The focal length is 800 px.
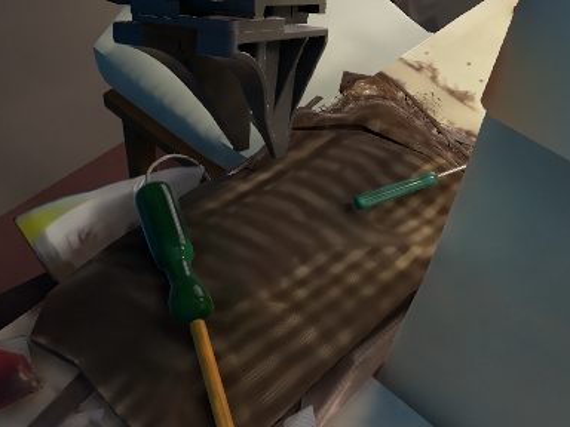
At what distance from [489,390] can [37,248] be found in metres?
0.35

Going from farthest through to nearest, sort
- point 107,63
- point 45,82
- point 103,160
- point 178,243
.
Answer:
point 45,82
point 103,160
point 107,63
point 178,243

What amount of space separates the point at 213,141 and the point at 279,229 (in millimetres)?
518

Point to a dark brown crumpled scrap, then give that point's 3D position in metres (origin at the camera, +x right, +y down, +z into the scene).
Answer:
[376, 117], at (0.060, -0.063, 0.522)

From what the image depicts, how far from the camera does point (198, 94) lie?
448 mm

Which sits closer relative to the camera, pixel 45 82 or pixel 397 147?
pixel 397 147

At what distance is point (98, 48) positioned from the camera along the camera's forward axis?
1.02 meters

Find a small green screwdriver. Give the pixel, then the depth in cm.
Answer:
(431, 177), 47.8 cm

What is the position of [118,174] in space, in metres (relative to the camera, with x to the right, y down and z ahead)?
(-0.310, -0.073, 1.493)

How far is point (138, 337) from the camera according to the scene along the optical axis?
39.1 cm

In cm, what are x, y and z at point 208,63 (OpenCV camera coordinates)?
(-4.2, -8.3, 44.2)

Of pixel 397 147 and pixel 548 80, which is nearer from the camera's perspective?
pixel 548 80

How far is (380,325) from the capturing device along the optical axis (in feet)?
1.39

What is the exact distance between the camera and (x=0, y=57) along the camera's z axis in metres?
1.70

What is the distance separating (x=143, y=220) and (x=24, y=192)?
1.10 m

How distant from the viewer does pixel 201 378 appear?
1.248 feet

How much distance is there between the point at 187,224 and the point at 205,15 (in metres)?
0.12

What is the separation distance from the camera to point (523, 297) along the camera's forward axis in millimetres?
301

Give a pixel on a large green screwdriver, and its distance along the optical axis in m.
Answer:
(165, 236), 0.417 m

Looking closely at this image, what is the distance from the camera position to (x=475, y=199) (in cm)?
29.1
